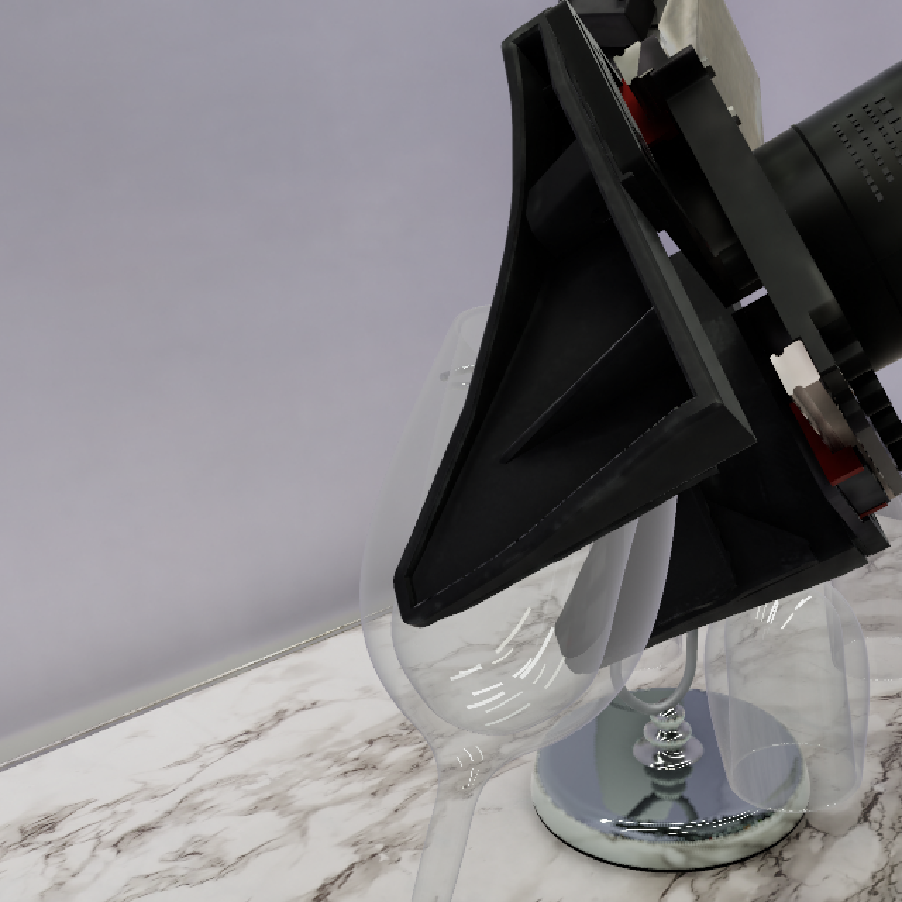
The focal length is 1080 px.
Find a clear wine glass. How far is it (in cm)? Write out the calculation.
Pixel: (785, 660)
Endpoints: (711, 718), (869, 686)
Size in the image = sqrt((869 - 711)^2 + (718 - 686)^2) = 161 px
Physical size ≈ 6.7 cm
Depth = focal length * physical size / size in the image = 1080 * 6.7 / 161 = 44.9 cm
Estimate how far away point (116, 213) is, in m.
0.67
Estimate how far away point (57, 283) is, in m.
0.65
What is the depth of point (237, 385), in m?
0.75
